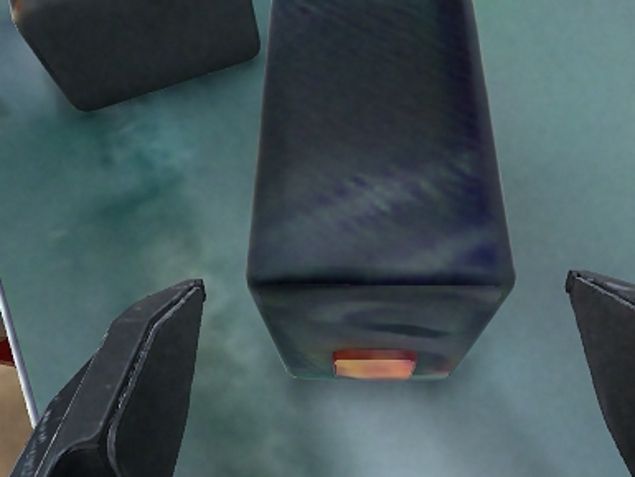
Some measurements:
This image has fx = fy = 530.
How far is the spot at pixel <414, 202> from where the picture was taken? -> 110 mm
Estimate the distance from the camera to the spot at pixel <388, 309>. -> 117 mm
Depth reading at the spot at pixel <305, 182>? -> 114 mm
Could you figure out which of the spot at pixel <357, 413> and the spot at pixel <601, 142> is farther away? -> the spot at pixel <601, 142>
